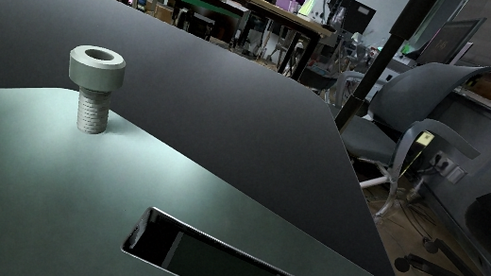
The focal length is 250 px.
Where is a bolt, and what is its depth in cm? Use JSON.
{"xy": [86, 65], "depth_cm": 6.0}
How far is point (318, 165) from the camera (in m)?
0.15
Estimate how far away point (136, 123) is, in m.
0.12
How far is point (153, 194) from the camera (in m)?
0.06
